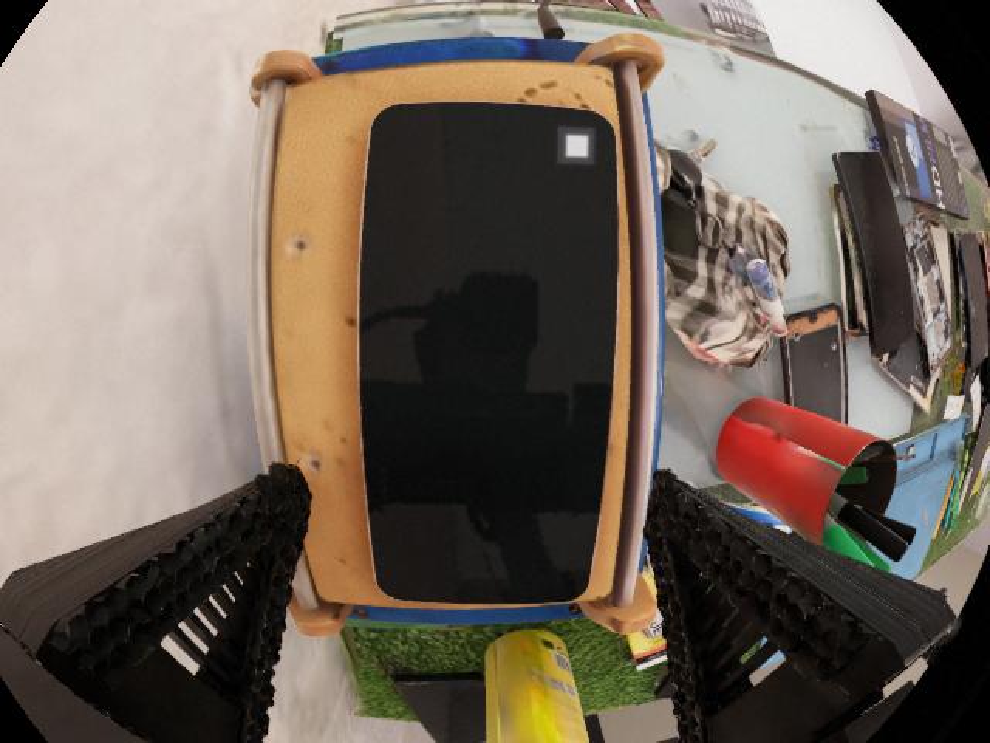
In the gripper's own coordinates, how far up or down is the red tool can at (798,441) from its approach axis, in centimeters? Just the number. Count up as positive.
-3.8

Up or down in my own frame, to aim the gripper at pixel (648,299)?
up

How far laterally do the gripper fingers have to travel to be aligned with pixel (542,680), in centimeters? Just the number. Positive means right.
3.7

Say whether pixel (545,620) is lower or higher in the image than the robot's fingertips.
Lower

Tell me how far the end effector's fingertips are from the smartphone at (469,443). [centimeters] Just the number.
1.8

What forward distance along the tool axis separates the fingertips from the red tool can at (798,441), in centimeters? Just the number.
5.8

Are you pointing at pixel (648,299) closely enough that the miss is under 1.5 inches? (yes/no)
No

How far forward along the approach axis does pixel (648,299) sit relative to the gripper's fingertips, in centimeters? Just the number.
4.0

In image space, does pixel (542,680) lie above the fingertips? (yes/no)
No

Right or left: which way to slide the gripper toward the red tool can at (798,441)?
right

